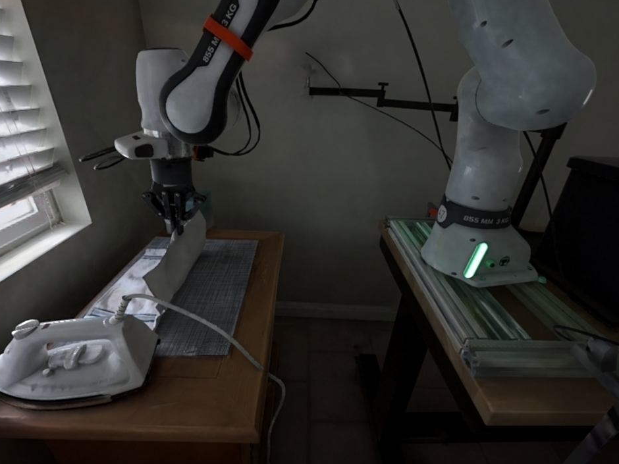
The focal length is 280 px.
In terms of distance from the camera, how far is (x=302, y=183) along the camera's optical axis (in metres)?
1.169

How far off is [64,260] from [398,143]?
1.096 m

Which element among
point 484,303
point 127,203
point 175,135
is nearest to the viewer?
point 175,135

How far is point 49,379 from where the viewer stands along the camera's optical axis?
437 millimetres

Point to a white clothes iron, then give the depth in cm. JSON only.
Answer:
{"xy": [81, 364], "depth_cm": 45.4}

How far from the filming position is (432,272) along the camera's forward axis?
24.16 inches

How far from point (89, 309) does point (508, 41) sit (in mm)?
901

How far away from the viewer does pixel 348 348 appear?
1341 millimetres

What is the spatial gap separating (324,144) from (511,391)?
0.919m

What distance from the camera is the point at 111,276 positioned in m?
0.839

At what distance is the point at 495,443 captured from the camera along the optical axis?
3.345 ft

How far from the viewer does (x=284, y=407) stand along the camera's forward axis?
1084 mm

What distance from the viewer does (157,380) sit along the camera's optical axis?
0.491 metres

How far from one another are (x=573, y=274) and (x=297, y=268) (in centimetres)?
97.4

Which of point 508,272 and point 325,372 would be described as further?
point 325,372

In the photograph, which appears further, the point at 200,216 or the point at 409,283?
the point at 200,216

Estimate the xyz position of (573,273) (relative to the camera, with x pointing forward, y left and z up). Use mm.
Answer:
(642, -589, -92)

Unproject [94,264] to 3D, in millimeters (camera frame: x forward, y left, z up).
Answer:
(766, 583, -89)
